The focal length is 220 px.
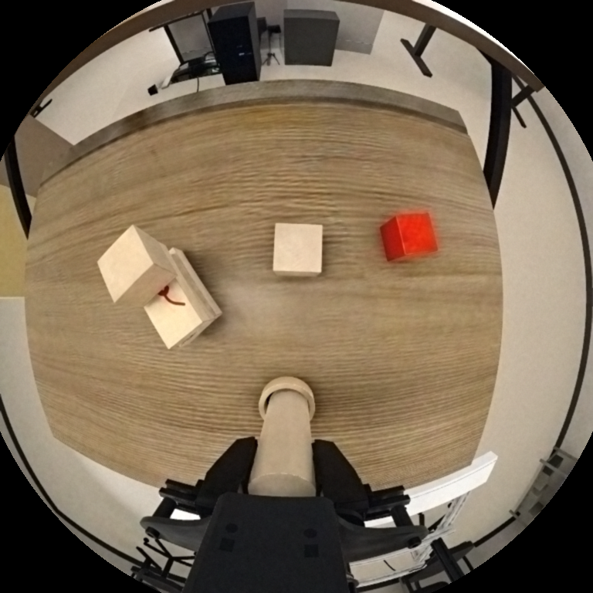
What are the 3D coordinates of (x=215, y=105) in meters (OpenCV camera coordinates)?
(-0.082, -0.195, 0.160)

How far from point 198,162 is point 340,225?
5.37 inches

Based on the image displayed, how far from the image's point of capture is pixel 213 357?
0.161 meters

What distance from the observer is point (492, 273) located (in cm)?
16.6

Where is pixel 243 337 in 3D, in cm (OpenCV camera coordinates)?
(-3.9, 3.0, 16.2)

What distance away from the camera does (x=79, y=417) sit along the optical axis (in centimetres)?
15.8

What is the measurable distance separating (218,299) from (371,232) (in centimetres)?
12.8

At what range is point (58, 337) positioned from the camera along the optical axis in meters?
0.157

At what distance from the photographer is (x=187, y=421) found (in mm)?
161

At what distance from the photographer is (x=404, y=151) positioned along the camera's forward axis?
0.538ft

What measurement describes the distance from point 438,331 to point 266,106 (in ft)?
0.860

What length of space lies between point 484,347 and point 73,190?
501mm

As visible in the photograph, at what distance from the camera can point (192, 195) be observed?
160mm

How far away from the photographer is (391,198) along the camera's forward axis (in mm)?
164
